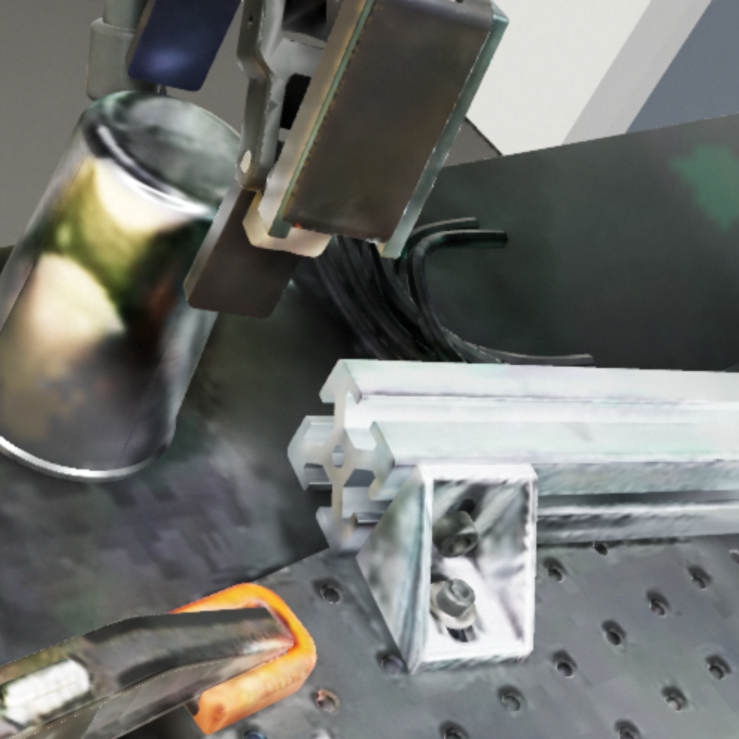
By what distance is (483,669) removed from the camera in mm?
431

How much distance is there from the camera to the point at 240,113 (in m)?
2.051

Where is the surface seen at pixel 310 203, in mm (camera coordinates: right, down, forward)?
(-12, -34, 326)

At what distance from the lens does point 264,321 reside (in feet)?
1.711

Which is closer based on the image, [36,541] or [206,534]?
[36,541]

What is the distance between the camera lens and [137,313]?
1.320 ft

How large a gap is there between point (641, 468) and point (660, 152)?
0.318 meters

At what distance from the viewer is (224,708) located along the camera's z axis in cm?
37.0

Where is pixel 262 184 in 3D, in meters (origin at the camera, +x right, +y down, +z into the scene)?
(-0.023, -0.040, 0.346)

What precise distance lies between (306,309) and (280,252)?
0.544 feet

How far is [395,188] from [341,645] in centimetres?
13.9

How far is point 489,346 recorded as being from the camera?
22.37 inches

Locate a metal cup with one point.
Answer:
(52, 332)

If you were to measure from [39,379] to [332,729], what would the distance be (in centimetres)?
11.8

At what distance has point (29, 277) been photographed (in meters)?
0.409

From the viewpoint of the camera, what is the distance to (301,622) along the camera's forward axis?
1.361ft
